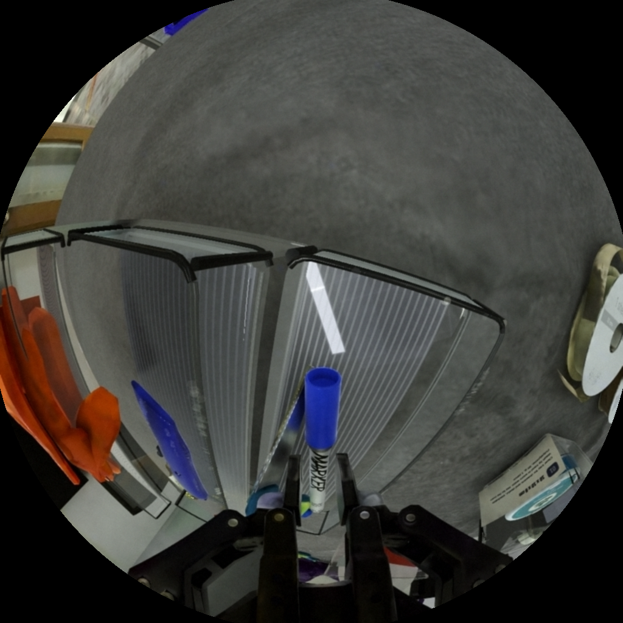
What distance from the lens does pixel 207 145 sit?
8.7cm

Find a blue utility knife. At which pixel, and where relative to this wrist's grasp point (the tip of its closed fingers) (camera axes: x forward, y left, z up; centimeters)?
[157,417], offset (-1.7, 8.7, 3.2)

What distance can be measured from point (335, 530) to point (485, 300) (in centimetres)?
33.8

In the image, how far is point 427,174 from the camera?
72 millimetres

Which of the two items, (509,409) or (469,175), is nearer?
(469,175)

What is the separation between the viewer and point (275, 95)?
2.81 inches

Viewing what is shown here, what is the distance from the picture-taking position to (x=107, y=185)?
117 millimetres

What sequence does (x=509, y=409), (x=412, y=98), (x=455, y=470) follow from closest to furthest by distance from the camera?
(x=412, y=98) → (x=509, y=409) → (x=455, y=470)

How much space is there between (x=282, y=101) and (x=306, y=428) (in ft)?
0.531

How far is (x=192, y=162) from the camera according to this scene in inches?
3.63

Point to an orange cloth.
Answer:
(104, 415)

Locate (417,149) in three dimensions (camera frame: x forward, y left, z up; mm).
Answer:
(68, -45, 69)

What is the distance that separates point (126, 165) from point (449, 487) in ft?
1.258

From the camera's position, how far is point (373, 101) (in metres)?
0.063

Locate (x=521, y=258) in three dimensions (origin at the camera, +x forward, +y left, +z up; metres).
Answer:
(0.066, -0.096, 0.024)

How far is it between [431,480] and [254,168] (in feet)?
0.802

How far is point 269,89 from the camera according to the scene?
0.071 m

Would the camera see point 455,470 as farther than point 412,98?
Yes

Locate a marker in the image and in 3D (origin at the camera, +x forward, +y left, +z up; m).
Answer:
(316,461), at (0.106, -0.003, -0.086)

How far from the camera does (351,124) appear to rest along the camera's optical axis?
0.233 feet

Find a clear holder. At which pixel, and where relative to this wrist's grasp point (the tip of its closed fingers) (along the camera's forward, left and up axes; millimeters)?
[482, 494], offset (-2, -147, -73)
